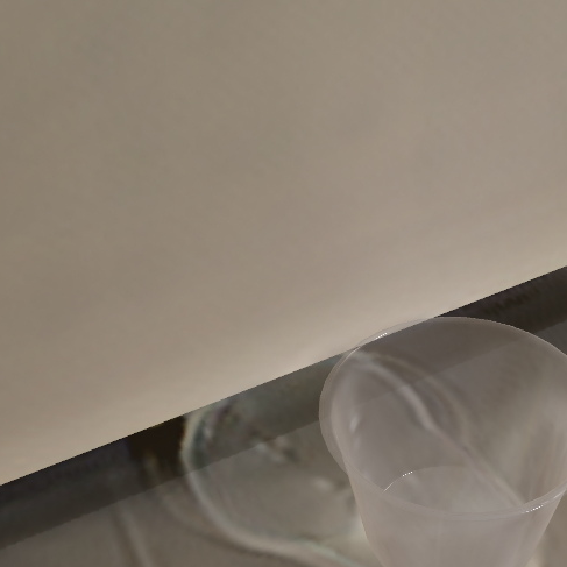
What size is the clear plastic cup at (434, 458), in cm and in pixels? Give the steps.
Actual span ≈ 6.0 cm
Edges: (372, 550), (521, 330)
Span in pixels = sqrt((521 - 372)^2 + (550 - 330)^2) = 266 px
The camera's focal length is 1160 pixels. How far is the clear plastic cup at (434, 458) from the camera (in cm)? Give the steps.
Depth = focal length * actual span / span in pixels = 1160 * 6.0 / 266 = 26.2 cm
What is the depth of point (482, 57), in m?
0.239
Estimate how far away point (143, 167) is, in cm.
21.6
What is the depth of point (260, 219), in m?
0.237
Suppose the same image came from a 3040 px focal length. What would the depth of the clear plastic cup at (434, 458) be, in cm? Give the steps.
Depth = focal length * actual span / span in pixels = 3040 * 6.0 / 266 = 68.6 cm
